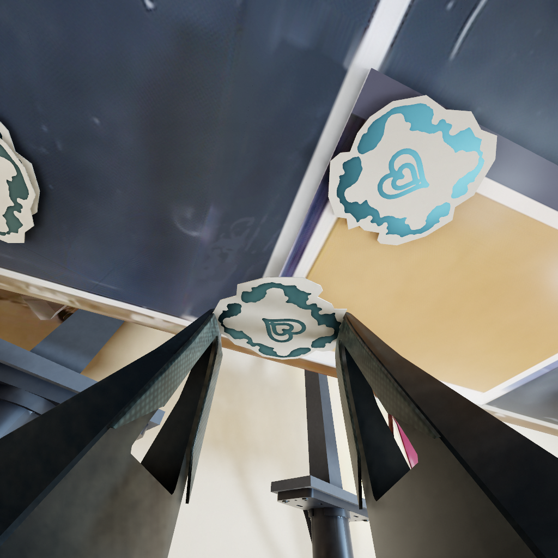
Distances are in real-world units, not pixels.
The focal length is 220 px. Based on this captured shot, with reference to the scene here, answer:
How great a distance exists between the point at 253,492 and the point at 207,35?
1052 mm

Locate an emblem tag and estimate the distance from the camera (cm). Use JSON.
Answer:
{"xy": [280, 309], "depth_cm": 8.9}

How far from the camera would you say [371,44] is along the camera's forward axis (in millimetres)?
70

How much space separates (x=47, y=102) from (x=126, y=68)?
0.036 m

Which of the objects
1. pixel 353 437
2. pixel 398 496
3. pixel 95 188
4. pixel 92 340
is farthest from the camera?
pixel 92 340

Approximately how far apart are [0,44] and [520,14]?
6.59 inches

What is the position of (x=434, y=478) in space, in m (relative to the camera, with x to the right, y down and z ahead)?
(0.029, 0.037, 0.041)

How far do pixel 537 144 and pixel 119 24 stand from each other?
154 mm

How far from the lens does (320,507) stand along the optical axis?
1.169ft

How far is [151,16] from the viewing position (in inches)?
2.71

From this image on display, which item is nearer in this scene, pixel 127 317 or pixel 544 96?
pixel 544 96

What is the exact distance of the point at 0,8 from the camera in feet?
0.228

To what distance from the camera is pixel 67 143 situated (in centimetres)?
9.1

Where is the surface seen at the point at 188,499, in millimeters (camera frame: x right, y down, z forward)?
(-29, 72, 71)

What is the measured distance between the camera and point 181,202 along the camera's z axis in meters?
0.103

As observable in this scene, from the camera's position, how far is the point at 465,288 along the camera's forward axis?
0.120 meters

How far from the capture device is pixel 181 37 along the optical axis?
7.1 cm

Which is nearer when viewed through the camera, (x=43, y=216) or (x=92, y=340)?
(x=43, y=216)
